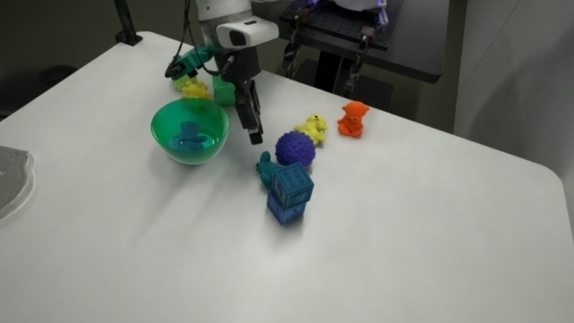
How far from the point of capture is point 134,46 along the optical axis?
904mm

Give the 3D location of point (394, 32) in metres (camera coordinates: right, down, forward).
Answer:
(0.305, -0.367, 0.899)

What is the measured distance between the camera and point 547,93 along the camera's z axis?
37.74 inches

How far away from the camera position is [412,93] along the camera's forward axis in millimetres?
1946

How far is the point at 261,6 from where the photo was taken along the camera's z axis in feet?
3.008

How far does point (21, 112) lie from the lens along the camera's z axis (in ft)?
2.325

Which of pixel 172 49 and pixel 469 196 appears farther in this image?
pixel 172 49

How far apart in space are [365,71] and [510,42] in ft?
2.600

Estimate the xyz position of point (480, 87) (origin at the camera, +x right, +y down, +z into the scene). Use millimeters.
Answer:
(981, -378, 1604)

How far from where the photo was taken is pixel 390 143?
0.765 metres

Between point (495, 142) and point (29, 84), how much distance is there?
87.29 inches

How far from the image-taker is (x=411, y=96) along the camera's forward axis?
1.925 metres

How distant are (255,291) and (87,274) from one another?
27.1cm

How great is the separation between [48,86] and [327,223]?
177.6 centimetres

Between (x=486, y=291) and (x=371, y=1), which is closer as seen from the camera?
(x=486, y=291)

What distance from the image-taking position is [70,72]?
5.733 feet

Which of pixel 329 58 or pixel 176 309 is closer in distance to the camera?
pixel 176 309
